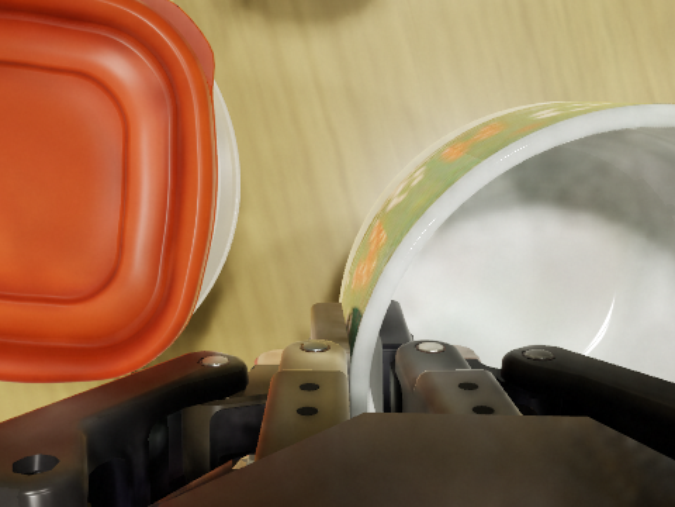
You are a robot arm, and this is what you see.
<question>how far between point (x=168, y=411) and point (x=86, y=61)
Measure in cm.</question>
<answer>about 12.5 centimeters</answer>
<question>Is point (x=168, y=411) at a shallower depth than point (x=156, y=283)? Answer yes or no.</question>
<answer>yes</answer>
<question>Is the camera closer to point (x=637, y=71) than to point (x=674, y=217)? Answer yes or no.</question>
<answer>no</answer>
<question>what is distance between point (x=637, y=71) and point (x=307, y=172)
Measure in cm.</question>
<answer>about 12.5 centimeters</answer>
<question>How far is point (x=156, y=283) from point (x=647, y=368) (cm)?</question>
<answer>about 15.0 centimeters</answer>
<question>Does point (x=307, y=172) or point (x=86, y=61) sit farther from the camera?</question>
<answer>point (x=307, y=172)</answer>
